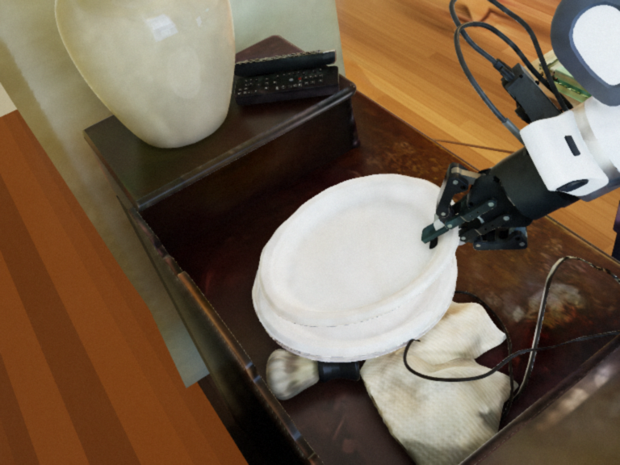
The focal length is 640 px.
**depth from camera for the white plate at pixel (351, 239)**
Approx. 81.3 centimeters

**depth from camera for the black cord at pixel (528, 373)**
Approx. 69.4 centimeters

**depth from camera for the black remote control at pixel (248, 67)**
Approx. 97.5 centimeters

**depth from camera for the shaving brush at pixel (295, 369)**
Approx. 73.5 centimeters

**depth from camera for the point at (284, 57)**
Approx. 97.1 centimeters

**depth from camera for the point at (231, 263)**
Approx. 91.6 centimeters

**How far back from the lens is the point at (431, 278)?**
Approx. 68.9 centimeters

